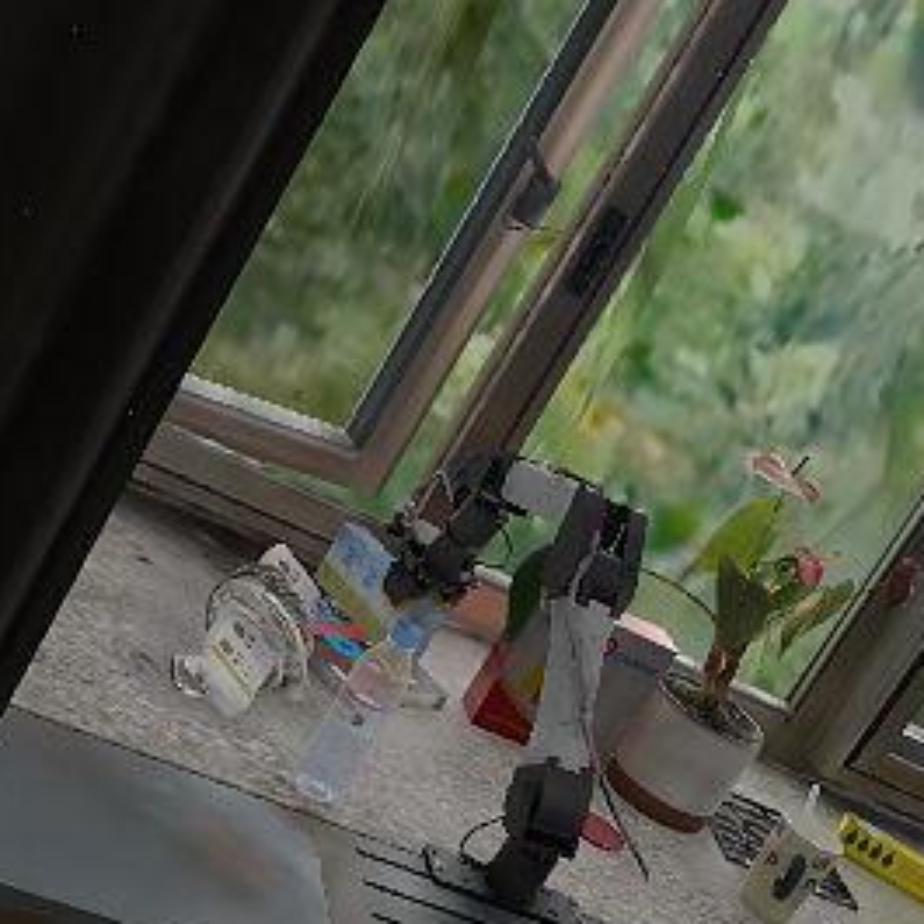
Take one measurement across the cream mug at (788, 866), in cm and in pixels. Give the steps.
True size ≈ 15.2 cm
Endpoints: (753, 913), (821, 823)
Size in the image = √((821 - 753)² + (913 - 823)²) = 113 px
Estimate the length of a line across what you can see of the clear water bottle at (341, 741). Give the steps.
True size ≈ 19.1 cm
Endpoints: (310, 794), (399, 645)
Size in the image = √((399 - 310)² + (794 - 645)²) = 174 px
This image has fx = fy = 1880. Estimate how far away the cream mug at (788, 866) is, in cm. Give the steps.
Distance = focal length · true size / size in the image = 1880 · 15.2 / 113 = 252.9 cm
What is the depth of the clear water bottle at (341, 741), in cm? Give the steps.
Distance = focal length · true size / size in the image = 1880 · 19.1 / 174 = 206.4 cm
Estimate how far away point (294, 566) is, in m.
2.312
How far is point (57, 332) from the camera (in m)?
1.410
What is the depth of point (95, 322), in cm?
138.7
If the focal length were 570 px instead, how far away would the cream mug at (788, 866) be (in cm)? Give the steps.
Distance = focal length · true size / size in the image = 570 · 15.2 / 113 = 76.7 cm
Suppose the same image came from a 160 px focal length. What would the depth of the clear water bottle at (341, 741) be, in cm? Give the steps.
Distance = focal length · true size / size in the image = 160 · 19.1 / 174 = 17.6 cm
